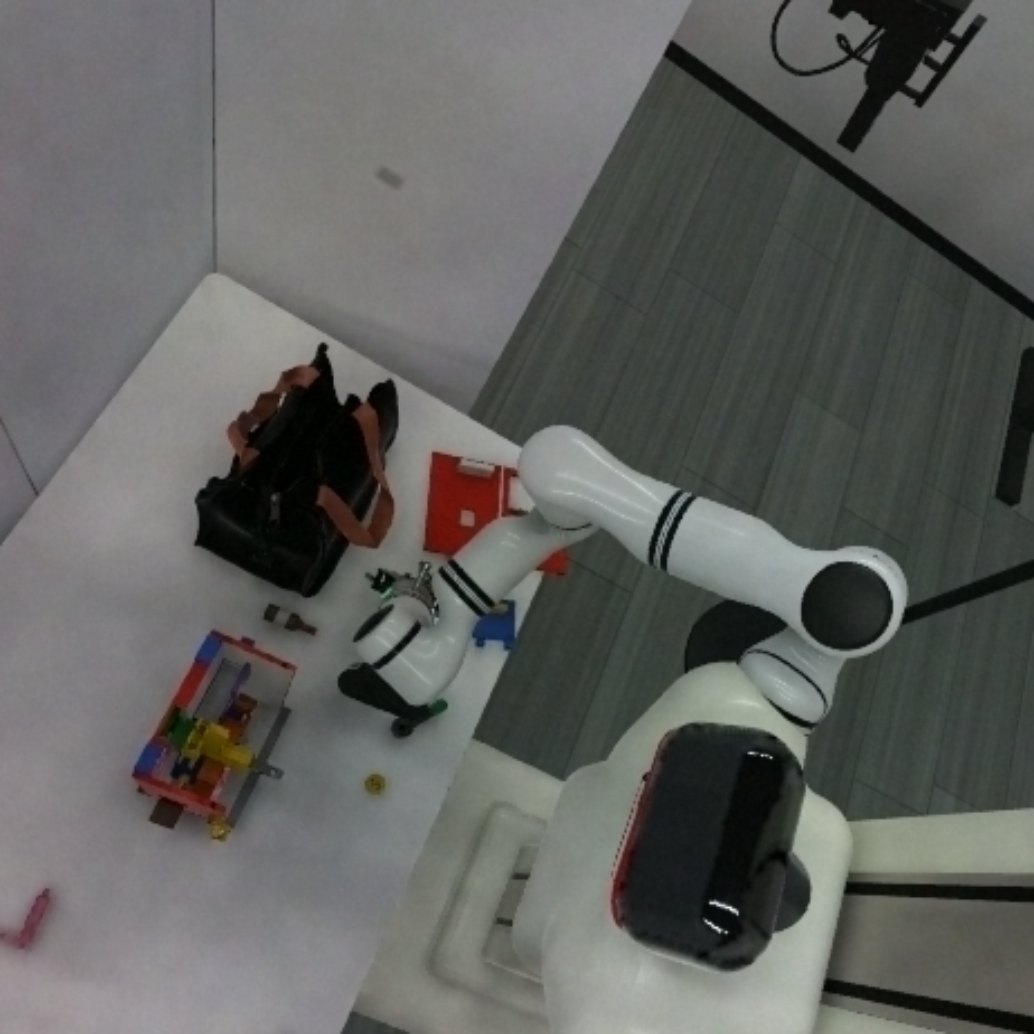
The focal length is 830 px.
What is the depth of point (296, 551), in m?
0.947
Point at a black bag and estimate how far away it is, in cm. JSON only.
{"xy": [318, 504], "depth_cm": 90.3}
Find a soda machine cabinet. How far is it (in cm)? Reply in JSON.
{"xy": [227, 802], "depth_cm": 95.3}
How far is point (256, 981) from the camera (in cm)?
92.8
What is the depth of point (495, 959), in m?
1.326
